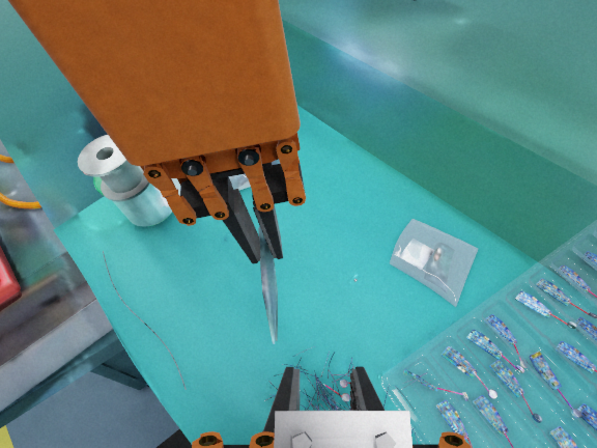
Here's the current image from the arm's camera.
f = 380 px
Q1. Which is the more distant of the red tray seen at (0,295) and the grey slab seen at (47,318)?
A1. The grey slab.

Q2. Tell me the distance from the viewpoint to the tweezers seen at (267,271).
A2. 10.9 inches.

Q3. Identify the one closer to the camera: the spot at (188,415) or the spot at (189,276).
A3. The spot at (188,415).

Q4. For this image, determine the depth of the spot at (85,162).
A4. 13.8 inches.

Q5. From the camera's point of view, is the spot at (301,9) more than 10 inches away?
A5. Yep.

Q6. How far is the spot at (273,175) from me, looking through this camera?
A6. 9.1 inches.

